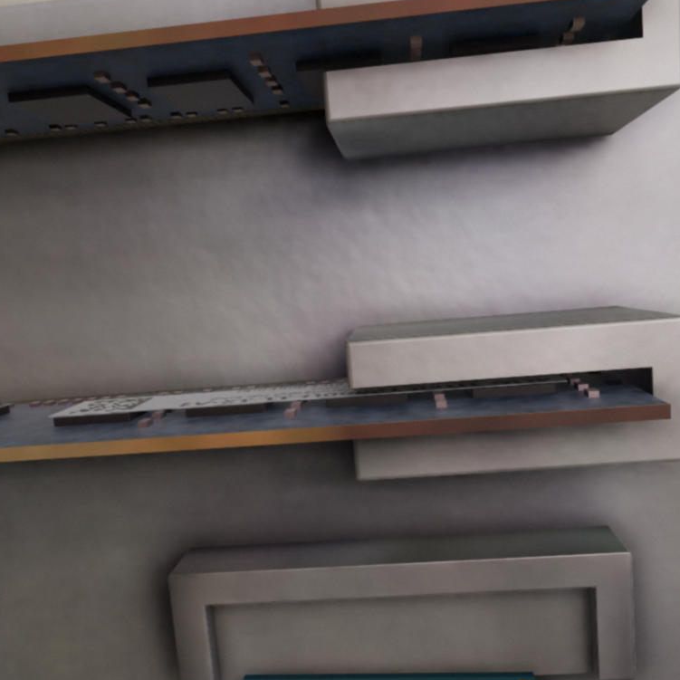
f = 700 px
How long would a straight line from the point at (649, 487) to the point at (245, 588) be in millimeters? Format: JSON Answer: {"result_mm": 54}
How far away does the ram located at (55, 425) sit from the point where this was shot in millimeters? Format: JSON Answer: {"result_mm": 76}
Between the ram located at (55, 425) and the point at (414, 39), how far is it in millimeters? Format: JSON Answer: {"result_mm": 53}
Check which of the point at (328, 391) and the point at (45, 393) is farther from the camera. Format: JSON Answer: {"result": "point at (45, 393)"}
